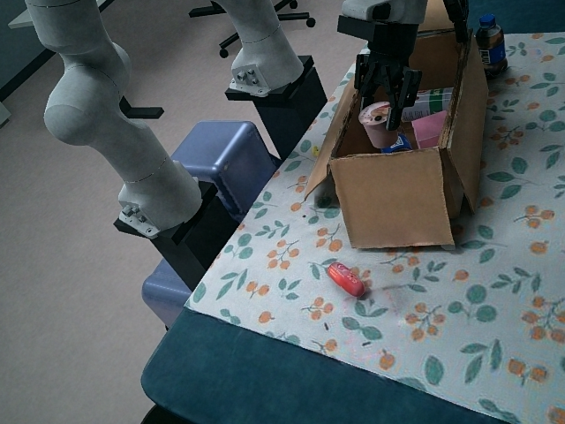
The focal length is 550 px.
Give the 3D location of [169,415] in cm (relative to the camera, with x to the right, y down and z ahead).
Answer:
(-32.2, 58.2, 156.2)

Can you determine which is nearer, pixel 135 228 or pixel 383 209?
pixel 383 209

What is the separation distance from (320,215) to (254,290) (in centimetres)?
20.3

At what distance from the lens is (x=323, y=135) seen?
127.6cm

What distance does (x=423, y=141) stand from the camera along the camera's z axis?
3.405 feet

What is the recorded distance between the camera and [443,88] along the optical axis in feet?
3.678

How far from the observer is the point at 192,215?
3.984 ft

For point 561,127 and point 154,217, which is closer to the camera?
point 561,127

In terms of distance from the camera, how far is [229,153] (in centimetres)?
137.3

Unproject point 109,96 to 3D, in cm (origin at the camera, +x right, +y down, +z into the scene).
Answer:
(-31.8, -21.2, 100.5)

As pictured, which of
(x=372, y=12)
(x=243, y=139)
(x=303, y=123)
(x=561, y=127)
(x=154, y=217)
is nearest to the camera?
(x=372, y=12)

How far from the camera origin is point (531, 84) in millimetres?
1134

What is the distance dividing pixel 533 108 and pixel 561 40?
0.234m

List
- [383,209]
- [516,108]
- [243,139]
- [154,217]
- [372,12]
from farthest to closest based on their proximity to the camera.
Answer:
[243,139], [154,217], [516,108], [383,209], [372,12]

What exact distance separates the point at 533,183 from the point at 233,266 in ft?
1.891

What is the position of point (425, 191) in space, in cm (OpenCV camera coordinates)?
(23.3, -3.4, 88.5)

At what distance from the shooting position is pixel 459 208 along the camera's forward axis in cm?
97.0

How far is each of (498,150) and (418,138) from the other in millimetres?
153

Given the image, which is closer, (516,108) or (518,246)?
(518,246)

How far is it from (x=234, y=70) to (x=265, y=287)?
723mm

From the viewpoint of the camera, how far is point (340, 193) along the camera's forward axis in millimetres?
960

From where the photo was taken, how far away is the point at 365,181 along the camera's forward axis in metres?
0.931

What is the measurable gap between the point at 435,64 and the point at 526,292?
20.93 inches
